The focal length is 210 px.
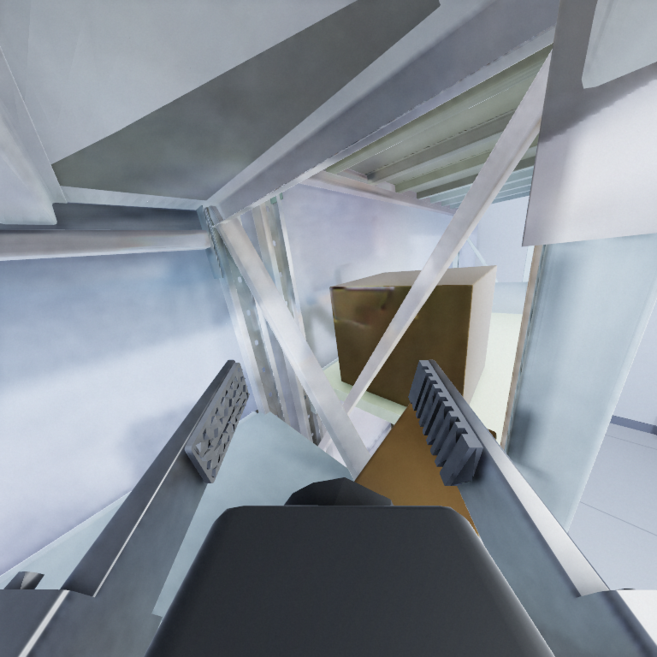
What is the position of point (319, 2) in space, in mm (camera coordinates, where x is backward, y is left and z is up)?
(-76, 3, 121)

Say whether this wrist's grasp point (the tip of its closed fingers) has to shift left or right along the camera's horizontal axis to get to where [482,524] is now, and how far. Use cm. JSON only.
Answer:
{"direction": "right", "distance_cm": 4.3}

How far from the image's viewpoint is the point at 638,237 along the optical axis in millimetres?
69

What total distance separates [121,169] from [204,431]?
9.03 inches

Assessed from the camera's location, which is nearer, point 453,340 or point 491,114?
point 453,340

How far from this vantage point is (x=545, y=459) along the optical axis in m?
0.11

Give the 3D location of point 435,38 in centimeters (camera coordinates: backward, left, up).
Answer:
(-9.5, -4.9, 13.4)

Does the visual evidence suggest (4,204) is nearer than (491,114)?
Yes

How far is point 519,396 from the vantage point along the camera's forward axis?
0.11 m

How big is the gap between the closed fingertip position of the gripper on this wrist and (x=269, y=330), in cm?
36.4

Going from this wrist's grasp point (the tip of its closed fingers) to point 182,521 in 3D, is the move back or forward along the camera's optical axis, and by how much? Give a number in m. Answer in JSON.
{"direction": "back", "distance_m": 0.039}

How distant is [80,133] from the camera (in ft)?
0.40

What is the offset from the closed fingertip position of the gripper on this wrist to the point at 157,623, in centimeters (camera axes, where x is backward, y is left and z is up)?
(4.7, 4.3, -4.8)

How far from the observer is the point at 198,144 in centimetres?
14.8

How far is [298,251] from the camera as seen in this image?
0.47m

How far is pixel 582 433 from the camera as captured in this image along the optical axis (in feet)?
0.31

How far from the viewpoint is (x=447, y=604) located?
0.49 inches

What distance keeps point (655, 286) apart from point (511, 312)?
2.932 ft

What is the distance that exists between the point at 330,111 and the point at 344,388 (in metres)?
0.42

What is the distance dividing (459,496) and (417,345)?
0.778 ft

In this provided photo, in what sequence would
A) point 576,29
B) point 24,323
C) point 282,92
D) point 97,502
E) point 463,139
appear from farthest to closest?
point 463,139
point 97,502
point 24,323
point 282,92
point 576,29

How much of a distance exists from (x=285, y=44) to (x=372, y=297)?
0.28 m

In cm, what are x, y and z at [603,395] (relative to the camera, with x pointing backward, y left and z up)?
(-8.6, -11.4, -2.8)

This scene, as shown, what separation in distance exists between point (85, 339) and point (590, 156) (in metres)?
0.43

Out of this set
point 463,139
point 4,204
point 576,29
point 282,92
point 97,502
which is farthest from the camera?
point 463,139

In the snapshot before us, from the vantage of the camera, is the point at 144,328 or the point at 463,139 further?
the point at 463,139

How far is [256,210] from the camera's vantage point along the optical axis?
13.90 inches
